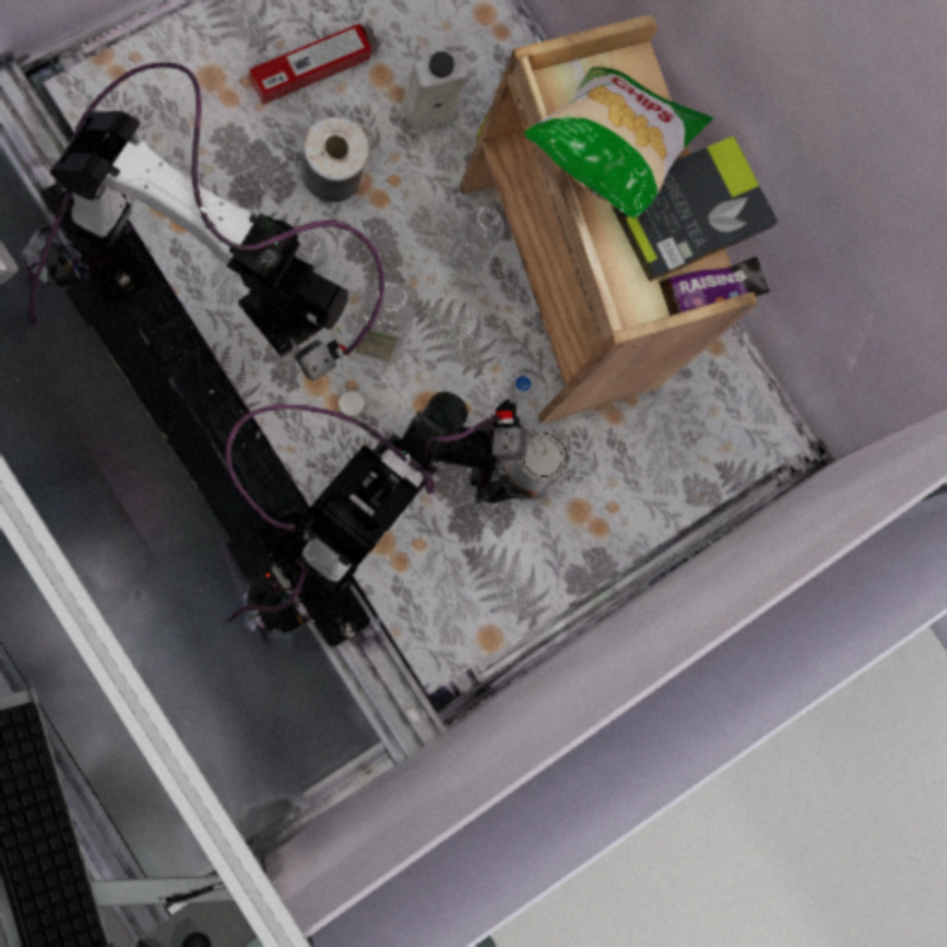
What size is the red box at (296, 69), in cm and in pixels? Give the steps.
Actual size ≈ 21.2 cm
Edge pixels: (253, 88), (375, 36)
Size in the image = sqrt((375 - 253)^2 + (88 - 36)^2) = 133 px
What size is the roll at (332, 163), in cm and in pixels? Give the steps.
Actual size ≈ 13.1 cm
Edge pixels: (325, 201), (342, 118)
Size in the image = sqrt((342 - 325)^2 + (201 - 118)^2) = 85 px
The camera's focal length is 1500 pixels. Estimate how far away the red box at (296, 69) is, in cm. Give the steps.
Depth = focal length * actual size / size in the image = 1500 * 21.2 / 133 = 239.1 cm
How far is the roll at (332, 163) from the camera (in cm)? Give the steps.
Depth = focal length * actual size / size in the image = 1500 * 13.1 / 85 = 231.2 cm
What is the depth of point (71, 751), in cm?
213.2
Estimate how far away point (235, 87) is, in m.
2.335
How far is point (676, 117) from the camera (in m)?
1.889
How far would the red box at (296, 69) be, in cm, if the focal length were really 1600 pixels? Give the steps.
Depth = focal length * actual size / size in the image = 1600 * 21.2 / 133 = 255.0 cm
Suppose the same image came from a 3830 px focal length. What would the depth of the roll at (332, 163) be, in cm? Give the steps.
Depth = focal length * actual size / size in the image = 3830 * 13.1 / 85 = 590.3 cm
